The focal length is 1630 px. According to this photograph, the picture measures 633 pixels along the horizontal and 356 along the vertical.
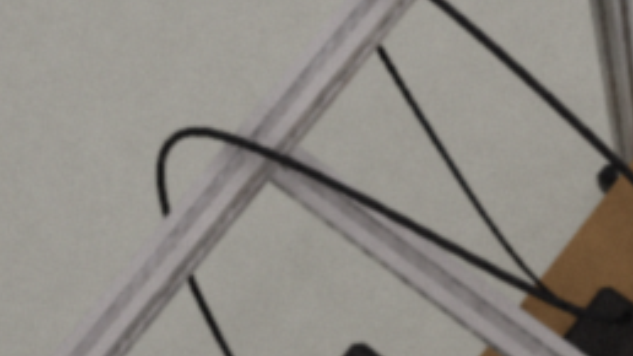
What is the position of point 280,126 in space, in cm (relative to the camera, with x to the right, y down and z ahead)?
(-1.6, -2.3, 74.1)

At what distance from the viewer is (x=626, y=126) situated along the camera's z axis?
120.7 centimetres

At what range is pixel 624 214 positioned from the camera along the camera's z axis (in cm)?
125.0

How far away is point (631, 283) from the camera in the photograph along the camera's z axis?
48.49 inches

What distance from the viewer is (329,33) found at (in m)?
0.75

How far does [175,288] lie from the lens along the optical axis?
0.74 m

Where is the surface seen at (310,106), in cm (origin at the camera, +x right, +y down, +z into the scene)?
(-0.3, -3.2, 74.4)

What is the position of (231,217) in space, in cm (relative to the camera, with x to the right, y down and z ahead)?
(-3.9, 1.8, 74.7)

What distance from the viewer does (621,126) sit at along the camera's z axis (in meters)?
1.24

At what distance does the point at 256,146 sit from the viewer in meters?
0.72

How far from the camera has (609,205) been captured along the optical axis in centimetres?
125.5

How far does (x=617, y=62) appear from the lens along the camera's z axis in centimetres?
109.7
